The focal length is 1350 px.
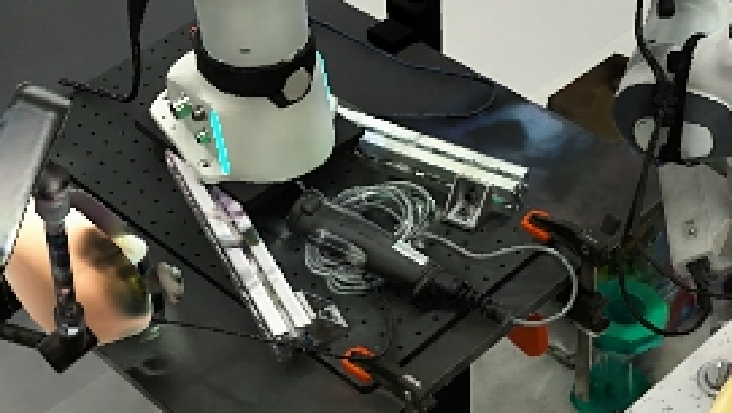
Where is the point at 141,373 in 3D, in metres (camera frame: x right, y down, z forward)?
(-0.223, 0.166, 1.330)

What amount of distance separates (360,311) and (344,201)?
14.0cm

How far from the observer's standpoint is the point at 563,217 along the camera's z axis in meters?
1.47

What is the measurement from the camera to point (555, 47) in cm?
288.6

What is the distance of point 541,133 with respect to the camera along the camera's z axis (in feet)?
5.16

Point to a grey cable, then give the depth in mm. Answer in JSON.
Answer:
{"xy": [401, 201], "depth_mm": 1444}

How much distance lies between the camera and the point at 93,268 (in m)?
1.23

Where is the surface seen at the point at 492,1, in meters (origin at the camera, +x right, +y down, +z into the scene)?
(0.279, -0.449, 3.022)

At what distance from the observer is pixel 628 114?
1184 millimetres

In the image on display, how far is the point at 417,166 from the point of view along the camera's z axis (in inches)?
58.29

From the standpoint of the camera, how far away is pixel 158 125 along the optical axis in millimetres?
1526

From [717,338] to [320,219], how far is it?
0.47 meters

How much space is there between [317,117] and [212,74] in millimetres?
127

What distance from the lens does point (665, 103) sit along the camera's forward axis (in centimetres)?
114.5
